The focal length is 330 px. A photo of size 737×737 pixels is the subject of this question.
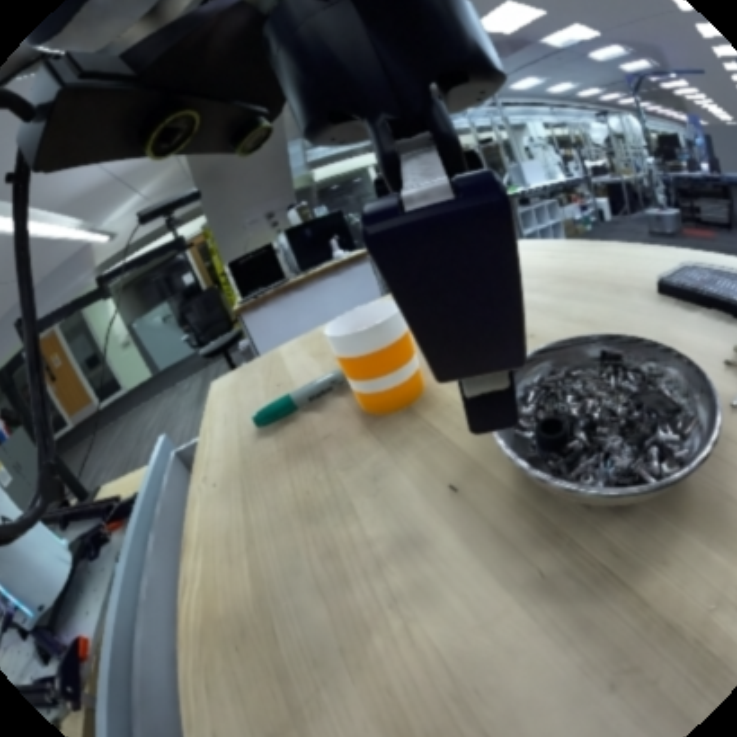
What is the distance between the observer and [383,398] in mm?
284

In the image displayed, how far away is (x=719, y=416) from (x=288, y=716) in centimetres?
25.3

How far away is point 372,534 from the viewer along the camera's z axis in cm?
18.3

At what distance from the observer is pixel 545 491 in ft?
0.531

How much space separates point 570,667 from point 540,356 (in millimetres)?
196

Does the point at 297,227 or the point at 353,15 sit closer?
the point at 353,15

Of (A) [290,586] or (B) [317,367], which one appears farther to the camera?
(B) [317,367]

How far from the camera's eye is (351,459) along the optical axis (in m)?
0.256

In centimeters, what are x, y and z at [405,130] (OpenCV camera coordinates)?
(0.9, -6.0, 6.8)

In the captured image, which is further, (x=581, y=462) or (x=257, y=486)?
(x=257, y=486)

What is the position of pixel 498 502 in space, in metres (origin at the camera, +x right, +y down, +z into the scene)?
(0.075, 0.077, 0.170)

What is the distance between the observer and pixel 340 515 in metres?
0.206

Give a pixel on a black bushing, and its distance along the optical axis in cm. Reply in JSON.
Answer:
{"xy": [545, 437], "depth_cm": 15.4}

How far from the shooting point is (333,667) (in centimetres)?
11.2

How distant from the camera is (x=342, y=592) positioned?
0.152m

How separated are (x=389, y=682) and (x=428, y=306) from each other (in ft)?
0.508

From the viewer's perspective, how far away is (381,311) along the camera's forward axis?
315mm

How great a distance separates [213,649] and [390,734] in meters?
0.115
